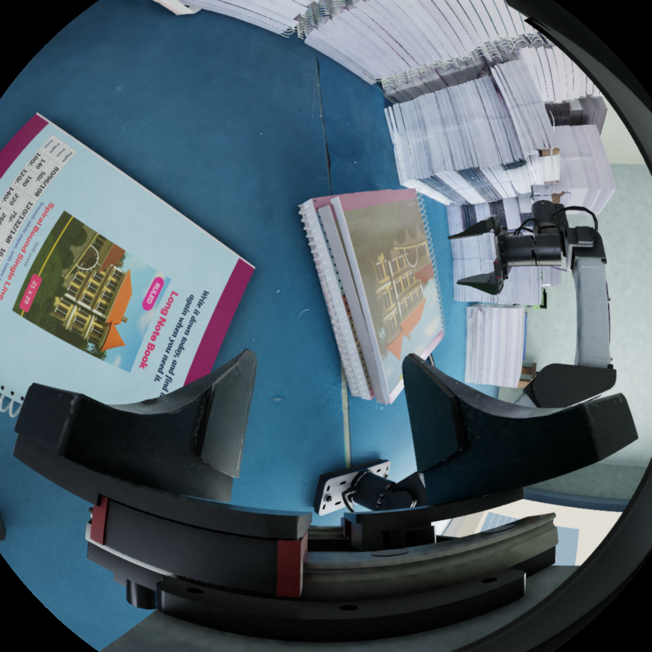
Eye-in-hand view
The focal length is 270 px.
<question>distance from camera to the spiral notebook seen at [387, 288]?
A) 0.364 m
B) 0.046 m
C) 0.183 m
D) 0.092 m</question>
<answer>A</answer>
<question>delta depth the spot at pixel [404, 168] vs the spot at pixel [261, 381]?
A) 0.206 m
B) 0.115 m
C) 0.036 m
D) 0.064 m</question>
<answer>A</answer>
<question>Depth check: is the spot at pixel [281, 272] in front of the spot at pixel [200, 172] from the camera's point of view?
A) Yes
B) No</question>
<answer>B</answer>
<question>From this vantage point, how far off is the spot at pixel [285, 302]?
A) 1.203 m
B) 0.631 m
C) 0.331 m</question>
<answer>C</answer>
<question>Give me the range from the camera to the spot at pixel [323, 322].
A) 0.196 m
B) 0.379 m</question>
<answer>B</answer>
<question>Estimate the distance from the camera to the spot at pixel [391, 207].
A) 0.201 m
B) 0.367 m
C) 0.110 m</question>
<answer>B</answer>
